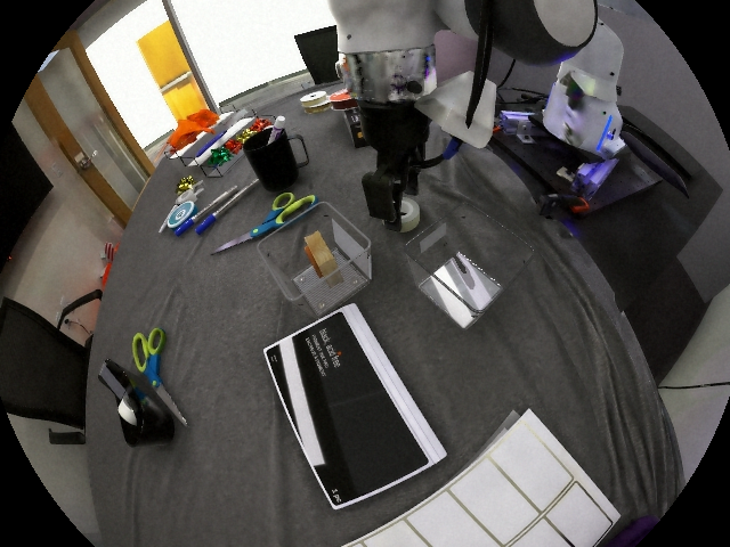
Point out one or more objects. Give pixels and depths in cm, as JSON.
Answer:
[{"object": "black mug", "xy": [269, 172], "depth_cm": 41.8}, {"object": "black tape dispenser", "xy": [154, 427], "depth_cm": 21.1}, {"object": "clear box", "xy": [478, 290], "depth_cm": 29.3}]

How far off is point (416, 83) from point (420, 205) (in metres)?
0.219

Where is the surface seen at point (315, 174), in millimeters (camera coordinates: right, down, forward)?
(-95, -189, 479)

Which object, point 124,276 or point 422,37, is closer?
point 422,37

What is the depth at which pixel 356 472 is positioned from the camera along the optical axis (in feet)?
0.649

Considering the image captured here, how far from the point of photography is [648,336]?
73.7 cm

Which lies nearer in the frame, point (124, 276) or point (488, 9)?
point (488, 9)

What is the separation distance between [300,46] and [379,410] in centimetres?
173.3

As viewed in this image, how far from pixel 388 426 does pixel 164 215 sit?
681 mm

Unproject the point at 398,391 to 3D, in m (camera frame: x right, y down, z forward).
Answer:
(0.033, 0.115, 0.239)

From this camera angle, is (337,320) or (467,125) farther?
(337,320)

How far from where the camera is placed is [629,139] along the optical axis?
0.321 meters

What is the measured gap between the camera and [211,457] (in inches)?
8.99

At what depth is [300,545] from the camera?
16.6cm

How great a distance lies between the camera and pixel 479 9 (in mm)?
92

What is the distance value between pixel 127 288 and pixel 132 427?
351mm

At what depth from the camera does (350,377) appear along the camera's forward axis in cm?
25.1

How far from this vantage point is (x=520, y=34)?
0.092 meters
